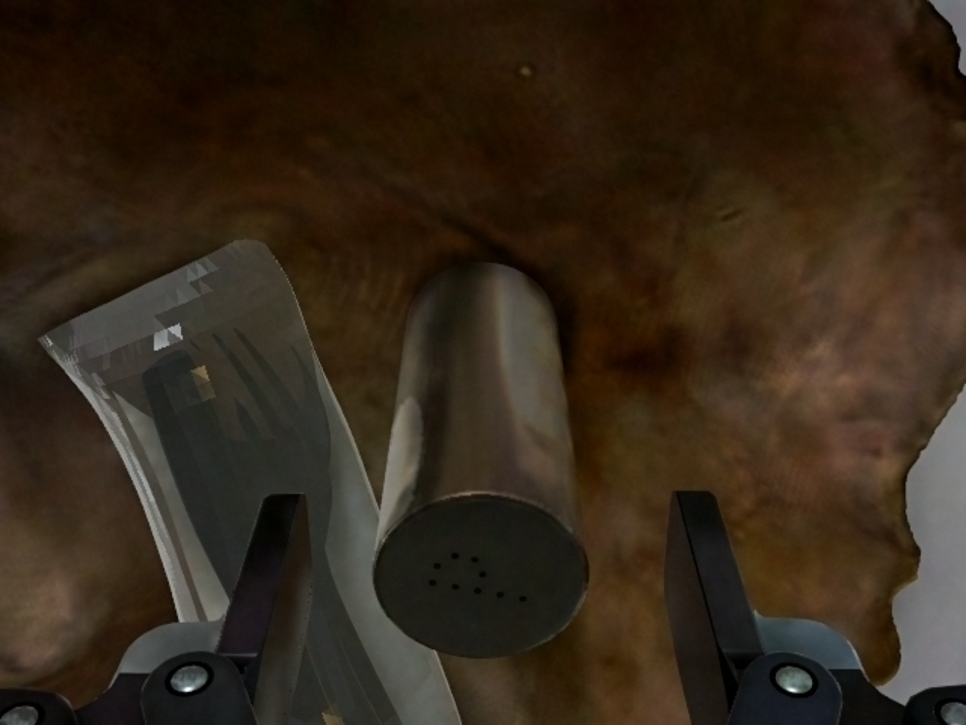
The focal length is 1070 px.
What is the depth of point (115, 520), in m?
0.23
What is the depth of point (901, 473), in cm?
20.6
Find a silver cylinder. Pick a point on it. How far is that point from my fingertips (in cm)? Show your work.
Where the fingertips would meet: at (488, 522), depth ≈ 17.8 cm
Silver cylinder: at (500, 452), depth ≈ 16.2 cm
Ahead = object depth - fingertip depth = 16.2 - 17.8 = -1.6 cm
Right of the fingertips ≈ 0.2 cm
Down from the fingertips ≈ -1.3 cm
Distance = √(ahead² + right² + down²) = √((-1.6)² + 0.2² + (-1.3)²) = 2.1 cm
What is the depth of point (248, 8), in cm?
17.7
